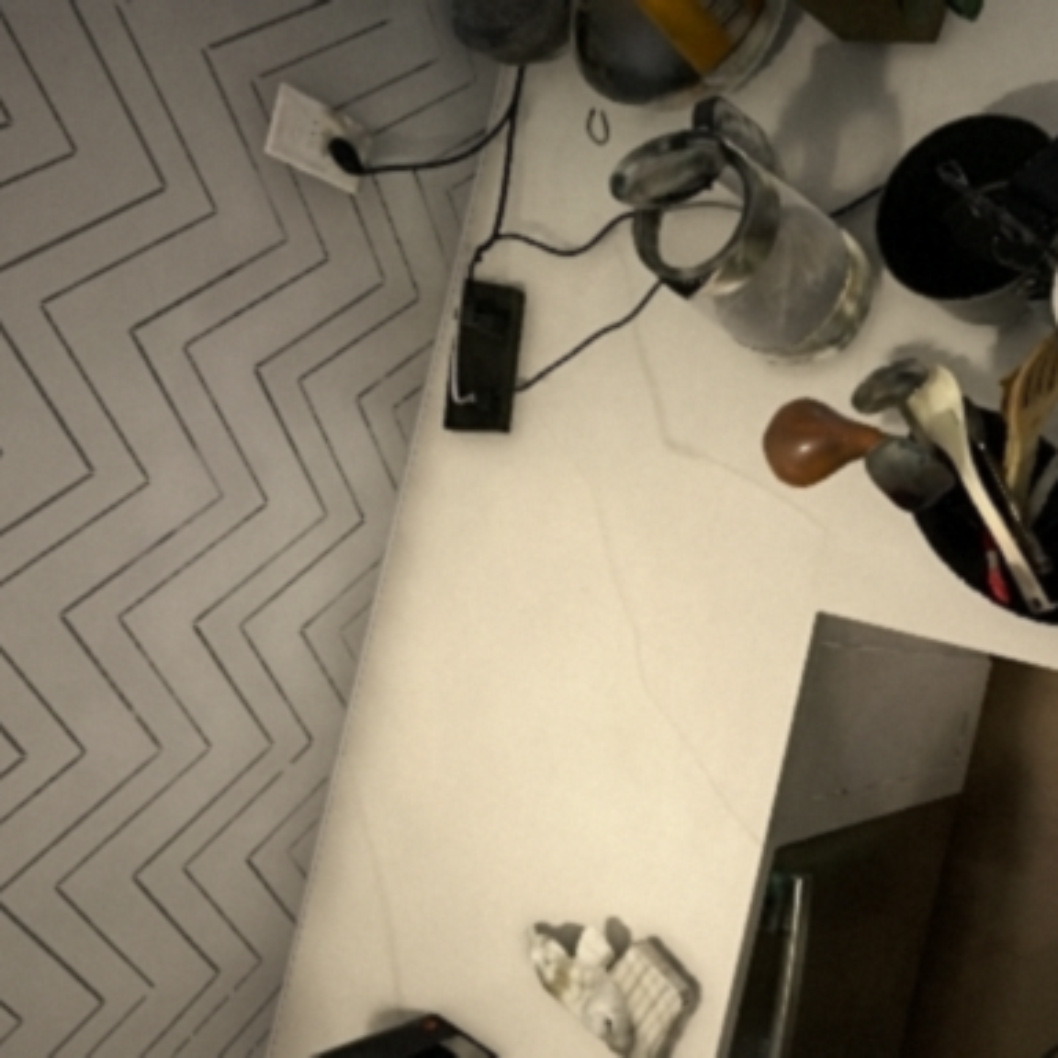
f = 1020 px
> Determine the physical width of the glass jug at <756, 296>. Measure in cm. Answer in JSON.
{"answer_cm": 14.7}
> camera to the metal spoon at <905, 458> distance pls
Measure in cm. Answer in JSON.
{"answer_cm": 78.7}
> What's the camera depth reading for the white spatula at <951, 436> in cm? Answer in JSON.
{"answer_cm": 83.4}
